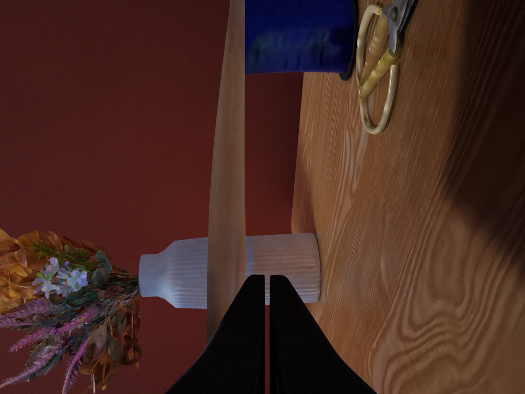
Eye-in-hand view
Tell me the sideways offset of the gold scissors located at (366,75) relative to the end effector.
Answer:
right 7.7 cm
Tool tip moves 50 cm along its heading. Still short of the gold scissors located at (366,75) afterwards? True or false?
Answer:
false
